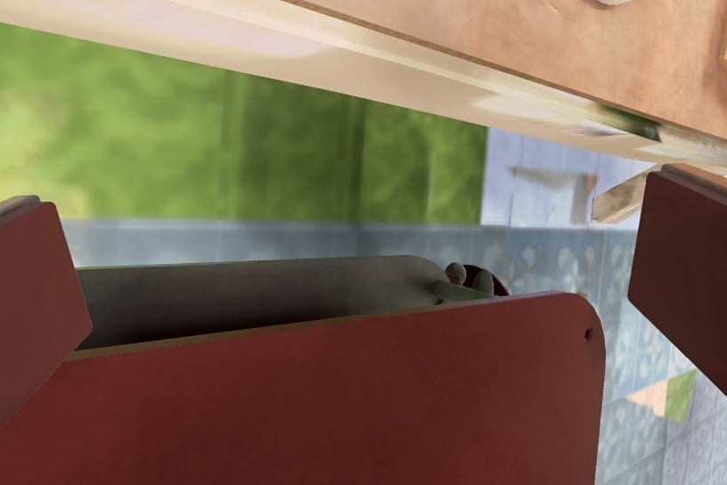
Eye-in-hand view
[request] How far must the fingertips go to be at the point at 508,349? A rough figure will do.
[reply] Something like 27 centimetres.
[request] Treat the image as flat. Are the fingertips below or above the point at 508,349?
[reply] The fingertips appear above the point at 508,349 in the image.
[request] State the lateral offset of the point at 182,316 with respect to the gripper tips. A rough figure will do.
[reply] Close to 14 centimetres to the left.
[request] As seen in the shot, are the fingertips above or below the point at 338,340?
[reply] The fingertips appear above the point at 338,340 in the shot.
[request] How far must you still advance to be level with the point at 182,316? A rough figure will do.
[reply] About 25 centimetres.
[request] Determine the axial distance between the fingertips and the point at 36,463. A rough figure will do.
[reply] 6 centimetres.
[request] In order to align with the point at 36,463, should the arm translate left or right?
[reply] Hmm, left.
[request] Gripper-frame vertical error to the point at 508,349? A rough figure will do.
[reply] Shift 17 centimetres down.
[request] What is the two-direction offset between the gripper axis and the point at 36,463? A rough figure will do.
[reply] Move 12 centimetres to the left and 11 centimetres down.
